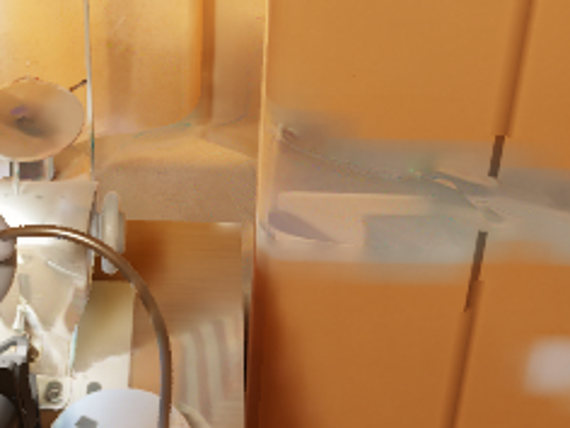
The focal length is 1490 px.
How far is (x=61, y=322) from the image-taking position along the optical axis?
144.2cm

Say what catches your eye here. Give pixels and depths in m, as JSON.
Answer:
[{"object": "round shallow dish", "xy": [20, 114], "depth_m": 1.418}]

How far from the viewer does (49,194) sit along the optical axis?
55.26 inches

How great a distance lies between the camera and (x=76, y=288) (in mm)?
1413

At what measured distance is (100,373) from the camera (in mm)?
1501

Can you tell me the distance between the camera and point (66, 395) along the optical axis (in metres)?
1.47
